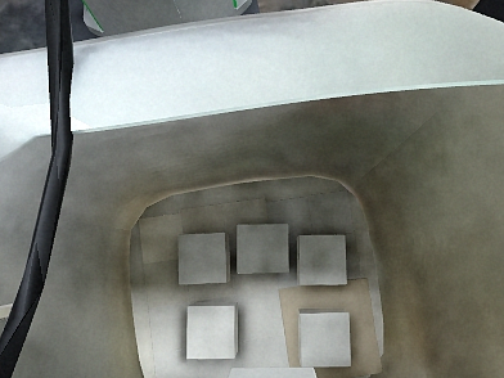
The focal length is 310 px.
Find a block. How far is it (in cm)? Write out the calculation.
Pixel: (197, 264)
Endpoints: (178, 259), (229, 257)
Apparent size = √((229 - 178)² + (259 - 257)²) = 51 px
Physical size ≈ 4.8 cm
Distance from the camera = focal length · physical size / apparent size = 310 · 4.8 / 51 = 29.2 cm
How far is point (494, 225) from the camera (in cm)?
16.1
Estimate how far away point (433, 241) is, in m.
0.229
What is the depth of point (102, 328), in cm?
27.1
